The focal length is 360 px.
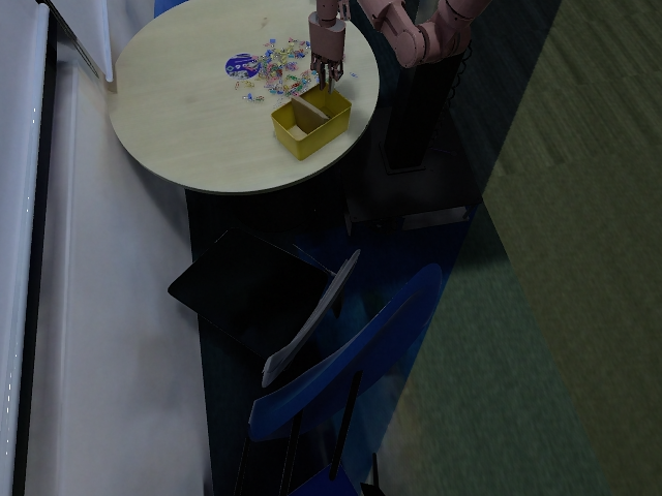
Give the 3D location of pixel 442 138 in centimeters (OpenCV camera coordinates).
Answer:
(50.3, -49.4, 165.0)

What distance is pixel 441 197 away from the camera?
1.534 m

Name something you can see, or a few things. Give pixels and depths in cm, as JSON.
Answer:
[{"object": "black chair", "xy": [284, 302], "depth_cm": 122.7}, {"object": "blue chair", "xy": [277, 413], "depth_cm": 72.8}, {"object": "yellow plastic box", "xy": [290, 140], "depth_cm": 103.7}]

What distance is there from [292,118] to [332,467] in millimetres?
1007

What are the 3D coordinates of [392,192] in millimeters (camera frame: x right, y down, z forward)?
(260, -234, 1542)

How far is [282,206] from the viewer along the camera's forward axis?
1849 mm

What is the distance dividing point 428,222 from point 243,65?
1.001m

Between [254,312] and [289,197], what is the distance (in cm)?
81.0

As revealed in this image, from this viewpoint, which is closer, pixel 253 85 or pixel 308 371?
pixel 308 371

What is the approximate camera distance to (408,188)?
1.550 m

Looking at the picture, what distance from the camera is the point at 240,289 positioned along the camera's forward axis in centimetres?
123.6

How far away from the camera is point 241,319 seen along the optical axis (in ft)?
3.924

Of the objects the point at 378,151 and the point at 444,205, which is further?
the point at 378,151

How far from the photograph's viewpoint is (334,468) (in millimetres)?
988

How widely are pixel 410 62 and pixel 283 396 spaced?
69.6 centimetres

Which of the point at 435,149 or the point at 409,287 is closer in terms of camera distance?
the point at 409,287

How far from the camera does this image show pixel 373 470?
1292 millimetres

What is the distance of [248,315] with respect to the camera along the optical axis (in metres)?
1.203
